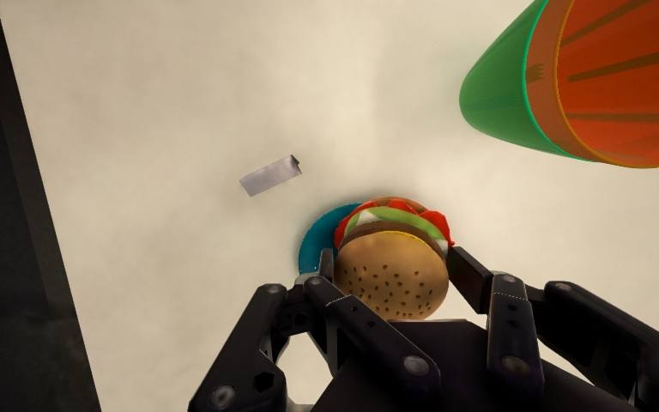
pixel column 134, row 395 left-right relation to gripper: left
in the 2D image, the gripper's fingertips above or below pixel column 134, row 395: above
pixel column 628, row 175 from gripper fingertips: 7.4 in
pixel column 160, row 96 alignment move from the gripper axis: left 6.3 in, up 4.1 in
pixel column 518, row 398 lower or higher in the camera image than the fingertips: lower
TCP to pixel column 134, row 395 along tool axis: 1.4 in
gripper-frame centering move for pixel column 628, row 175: right 7.0 in, up 1.9 in
